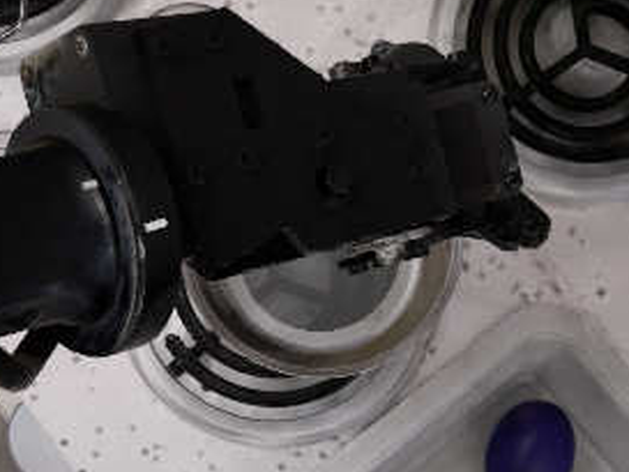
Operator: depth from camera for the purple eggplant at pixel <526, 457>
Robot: 0.579 meters
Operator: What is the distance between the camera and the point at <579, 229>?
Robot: 0.570 meters
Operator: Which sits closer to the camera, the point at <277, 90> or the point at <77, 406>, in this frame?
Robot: the point at <277, 90>
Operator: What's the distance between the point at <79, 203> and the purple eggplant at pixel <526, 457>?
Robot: 0.384 meters
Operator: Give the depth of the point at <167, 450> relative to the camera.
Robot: 0.553 meters
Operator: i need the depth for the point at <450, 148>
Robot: 0.323 meters
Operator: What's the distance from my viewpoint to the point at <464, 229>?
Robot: 0.319 meters
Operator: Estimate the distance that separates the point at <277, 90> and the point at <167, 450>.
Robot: 0.317 meters
